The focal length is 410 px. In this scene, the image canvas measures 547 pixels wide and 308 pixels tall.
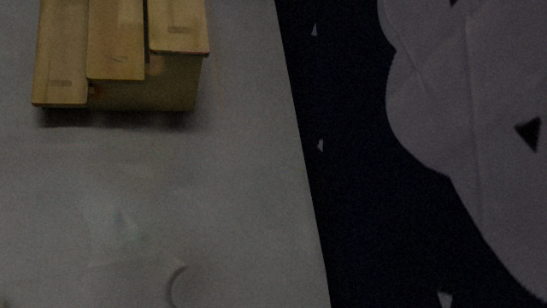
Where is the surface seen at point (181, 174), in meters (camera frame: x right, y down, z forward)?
(-0.128, 0.029, 0.572)

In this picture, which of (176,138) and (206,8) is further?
(206,8)

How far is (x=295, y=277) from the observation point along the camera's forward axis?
0.553 m

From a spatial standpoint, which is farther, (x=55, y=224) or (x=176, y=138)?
(x=176, y=138)

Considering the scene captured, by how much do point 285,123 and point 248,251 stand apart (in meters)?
0.214

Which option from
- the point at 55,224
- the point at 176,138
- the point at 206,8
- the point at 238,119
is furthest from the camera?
the point at 206,8

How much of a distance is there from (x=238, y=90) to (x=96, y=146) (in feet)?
0.754

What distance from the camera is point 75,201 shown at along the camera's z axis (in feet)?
1.709

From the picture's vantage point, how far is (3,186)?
50.6 cm

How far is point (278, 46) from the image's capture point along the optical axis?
71.6cm

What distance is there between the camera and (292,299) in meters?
0.540

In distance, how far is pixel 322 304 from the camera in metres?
0.547

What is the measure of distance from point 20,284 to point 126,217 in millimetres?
135

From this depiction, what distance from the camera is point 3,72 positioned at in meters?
0.568

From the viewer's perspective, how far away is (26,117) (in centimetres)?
55.0

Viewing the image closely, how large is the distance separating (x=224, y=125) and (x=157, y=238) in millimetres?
194

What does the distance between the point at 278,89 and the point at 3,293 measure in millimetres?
461

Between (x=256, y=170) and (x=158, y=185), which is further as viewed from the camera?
(x=256, y=170)

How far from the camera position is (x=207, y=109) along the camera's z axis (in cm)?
62.6

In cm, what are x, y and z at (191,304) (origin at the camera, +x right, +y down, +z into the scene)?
(-10.1, 18.5, 50.6)

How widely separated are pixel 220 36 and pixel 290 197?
0.300 meters

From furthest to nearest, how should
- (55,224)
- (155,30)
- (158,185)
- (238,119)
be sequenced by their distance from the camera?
1. (238,119)
2. (158,185)
3. (55,224)
4. (155,30)

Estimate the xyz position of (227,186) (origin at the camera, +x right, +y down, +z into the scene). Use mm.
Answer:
(-65, 46, 583)
